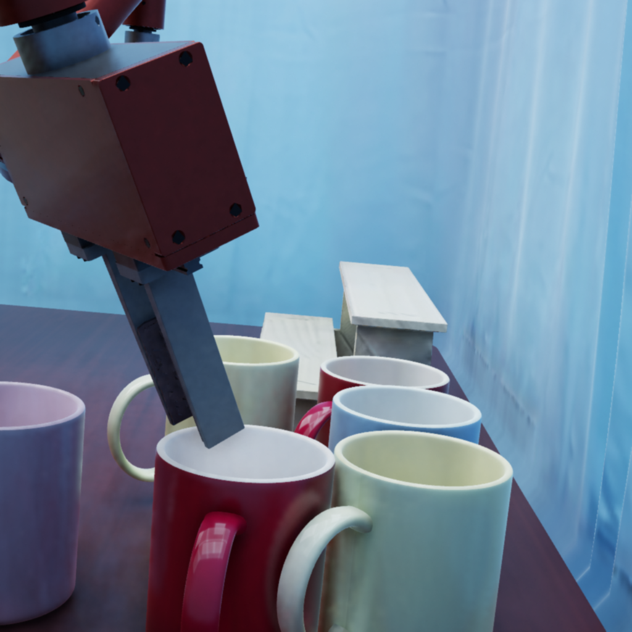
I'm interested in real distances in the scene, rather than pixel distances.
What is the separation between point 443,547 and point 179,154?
198 mm

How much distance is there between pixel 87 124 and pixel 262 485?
16.1 cm

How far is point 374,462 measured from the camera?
508mm

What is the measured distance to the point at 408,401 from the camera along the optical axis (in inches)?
23.72

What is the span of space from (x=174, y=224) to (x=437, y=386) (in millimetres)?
280

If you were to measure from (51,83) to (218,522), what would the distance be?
18.3 cm

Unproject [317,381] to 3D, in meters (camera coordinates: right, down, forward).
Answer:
(0.001, 0.049, 0.782)

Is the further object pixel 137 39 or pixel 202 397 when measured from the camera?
pixel 137 39

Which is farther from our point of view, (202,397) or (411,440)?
(411,440)

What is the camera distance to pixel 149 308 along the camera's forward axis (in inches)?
19.34

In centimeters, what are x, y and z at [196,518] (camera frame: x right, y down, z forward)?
(-5.0, 8.5, 43.5)

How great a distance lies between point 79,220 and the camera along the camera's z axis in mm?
445

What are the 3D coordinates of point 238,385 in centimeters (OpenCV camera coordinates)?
(-4.6, 4.2, 62.2)

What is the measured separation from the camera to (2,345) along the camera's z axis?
3.350ft

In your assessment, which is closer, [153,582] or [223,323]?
[153,582]

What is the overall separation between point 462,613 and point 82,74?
0.272 m

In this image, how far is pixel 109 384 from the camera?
0.915m

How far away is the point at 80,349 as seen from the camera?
103.5cm

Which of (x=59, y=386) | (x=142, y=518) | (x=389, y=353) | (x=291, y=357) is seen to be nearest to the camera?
(x=142, y=518)

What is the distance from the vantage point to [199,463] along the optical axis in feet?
1.632

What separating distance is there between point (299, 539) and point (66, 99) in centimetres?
19.9

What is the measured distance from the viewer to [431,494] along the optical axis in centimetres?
43.5

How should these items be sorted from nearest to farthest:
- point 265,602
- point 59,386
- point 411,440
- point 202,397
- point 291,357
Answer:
point 265,602 < point 202,397 < point 411,440 < point 291,357 < point 59,386
